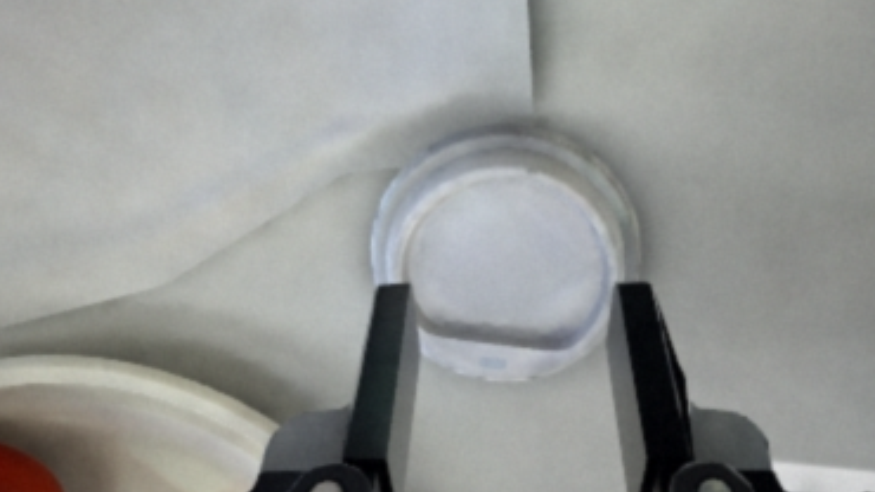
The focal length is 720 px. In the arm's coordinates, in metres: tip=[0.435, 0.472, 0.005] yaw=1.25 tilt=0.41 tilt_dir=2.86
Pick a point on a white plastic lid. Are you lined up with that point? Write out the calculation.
White plastic lid: pixel (528, 296)
Going straight down, the gripper lands at: (519, 196)
Error right in the picture ≈ 0.003 m
Error up in the picture ≈ -0.035 m
Picture right, in the arm's axes = (cos(yaw), sin(yaw)) = (cos(1.25), sin(1.25)) = (0.315, 0.949)
Picture up, in the arm's axes = (-sin(yaw), cos(yaw)) = (-0.949, 0.315)
Move = error right × picture right + error up × picture up = 0.003 × (0.315, 0.949) + (-0.035) × (-0.949, 0.315) = (0.034, -0.008) m
New position = tip + move = (0.435, 0.472) + (0.034, -0.008) = (0.469, 0.464) m
Length of the move = √(0.034² + (-0.008)²) = 0.035 m
Lined up (within 0.02 m)? 0.035 ≥ 0.02, so no
